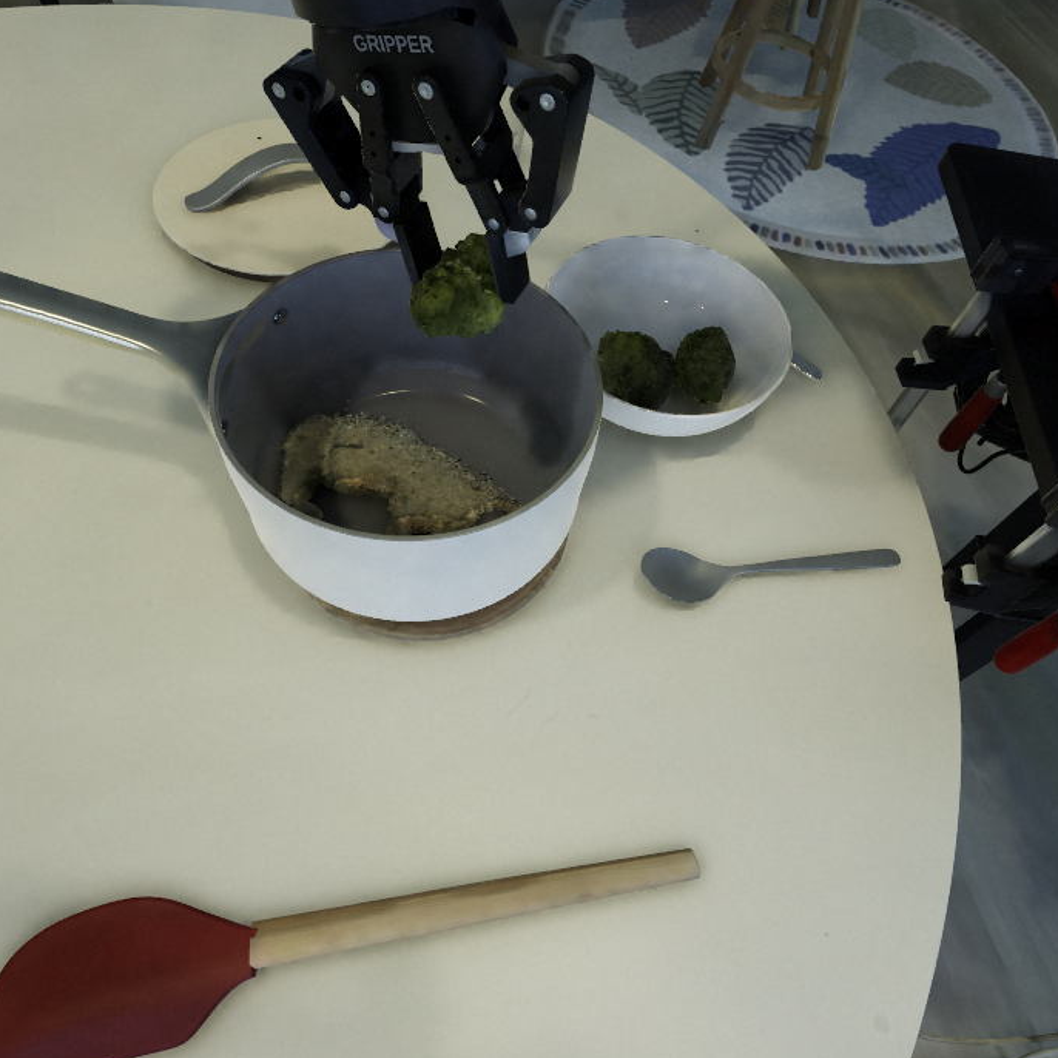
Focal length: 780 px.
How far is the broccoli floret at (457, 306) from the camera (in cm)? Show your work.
Real span ≈ 4.0 cm
Opposite edges: (441, 255), (467, 337)
Span in the image = √((467 − 441)² + (337 − 255)²) = 86 px
Distance = focal length × real span / span in the image = 780 × 4.0 / 86 = 36.3 cm
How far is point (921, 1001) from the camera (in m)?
0.383
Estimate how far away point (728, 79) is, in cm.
192.4
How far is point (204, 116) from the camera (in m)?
0.691
